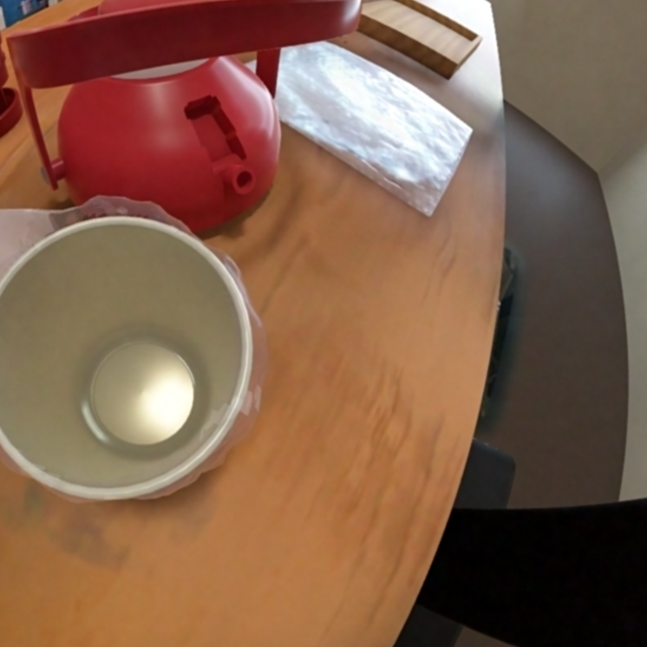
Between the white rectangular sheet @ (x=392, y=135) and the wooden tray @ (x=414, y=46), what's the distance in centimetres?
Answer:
approximately 20.8 centimetres
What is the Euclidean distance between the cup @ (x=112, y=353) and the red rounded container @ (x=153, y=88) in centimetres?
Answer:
approximately 11.5 centimetres
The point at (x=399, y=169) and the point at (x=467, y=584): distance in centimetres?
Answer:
approximately 42.9 centimetres
